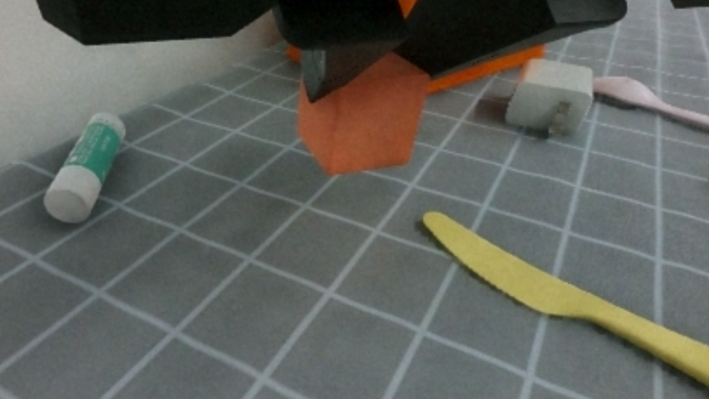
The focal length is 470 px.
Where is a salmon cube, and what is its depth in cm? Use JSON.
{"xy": [344, 126], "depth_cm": 16.1}
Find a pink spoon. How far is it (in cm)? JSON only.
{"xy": [629, 91], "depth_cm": 33.4}
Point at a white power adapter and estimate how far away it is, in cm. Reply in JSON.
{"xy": [535, 96], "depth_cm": 29.4}
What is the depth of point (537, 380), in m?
0.160
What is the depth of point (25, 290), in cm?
18.6
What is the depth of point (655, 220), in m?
0.233
